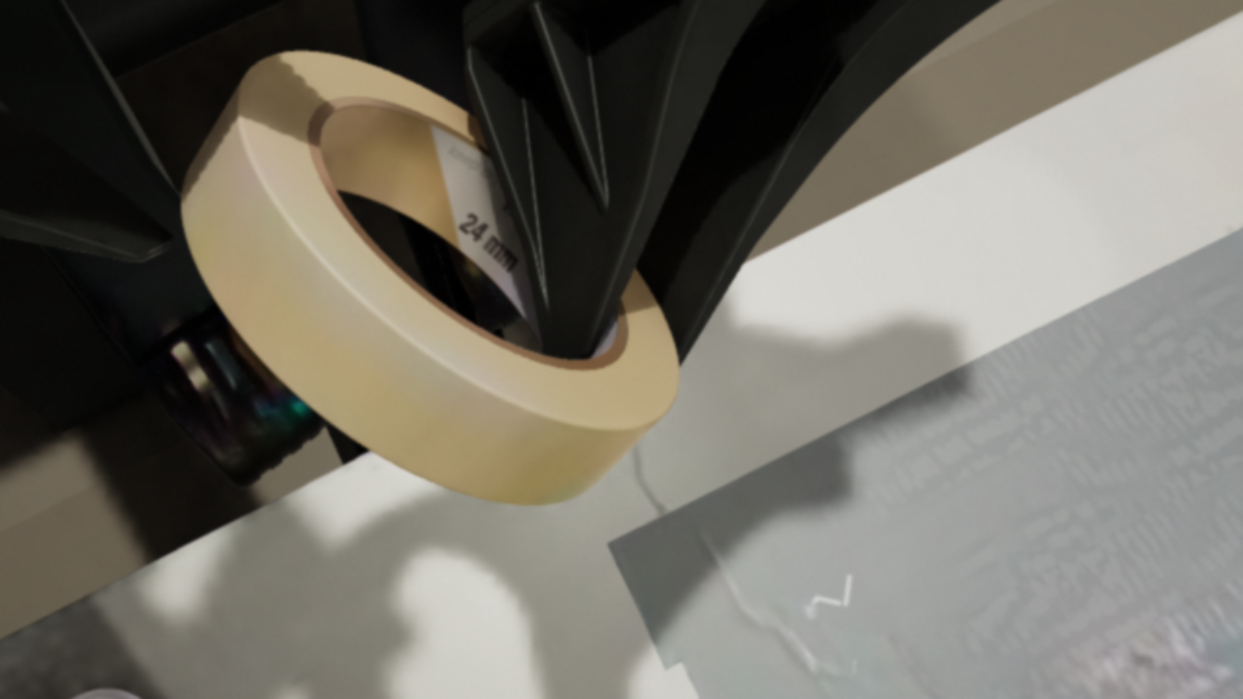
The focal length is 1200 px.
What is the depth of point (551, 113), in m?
0.276
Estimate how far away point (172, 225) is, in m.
0.685
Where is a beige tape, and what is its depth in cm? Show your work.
Position in the image: (318, 325)
Opposite edges: (226, 106), (611, 469)
Size in the image = √((611 − 226)² + (469 − 106)²) = 529 px
Real size ≈ 10.0 cm
Distance = focal length × real size / size in the image = 1200 × 10.0 / 529 = 22.7 cm
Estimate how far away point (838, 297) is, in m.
0.445
